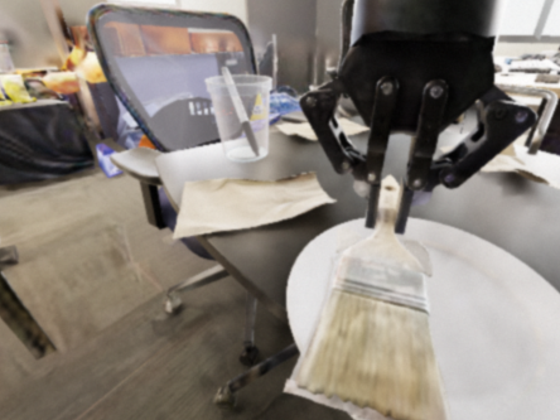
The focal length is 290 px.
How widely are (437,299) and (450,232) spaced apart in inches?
3.08

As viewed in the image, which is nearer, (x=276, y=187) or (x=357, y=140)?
(x=276, y=187)

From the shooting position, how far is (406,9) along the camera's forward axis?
0.381ft

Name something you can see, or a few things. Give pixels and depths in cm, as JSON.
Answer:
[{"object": "paint brush", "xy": [361, 319], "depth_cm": 13.5}, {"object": "tan napkin", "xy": [230, 201], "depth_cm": 33.1}, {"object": "clear cup", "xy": [249, 125], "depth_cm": 39.6}]

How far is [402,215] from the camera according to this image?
0.195 meters

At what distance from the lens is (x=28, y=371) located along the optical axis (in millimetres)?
963

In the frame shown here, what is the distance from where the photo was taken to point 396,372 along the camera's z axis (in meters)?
0.115

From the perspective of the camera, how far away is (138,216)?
165.7 centimetres

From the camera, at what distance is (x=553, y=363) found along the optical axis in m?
0.152

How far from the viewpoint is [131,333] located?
104.3cm

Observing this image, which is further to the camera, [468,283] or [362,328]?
[468,283]

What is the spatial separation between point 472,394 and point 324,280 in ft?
0.345

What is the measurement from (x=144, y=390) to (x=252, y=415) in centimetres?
32.2

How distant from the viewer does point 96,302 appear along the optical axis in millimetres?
1168

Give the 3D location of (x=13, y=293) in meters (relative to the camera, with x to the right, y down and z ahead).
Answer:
(-0.243, 0.074, 0.298)

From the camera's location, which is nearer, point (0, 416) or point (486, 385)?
point (486, 385)

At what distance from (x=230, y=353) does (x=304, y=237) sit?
818 mm

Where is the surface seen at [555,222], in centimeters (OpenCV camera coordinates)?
(29.0, 1.1, 27.1)
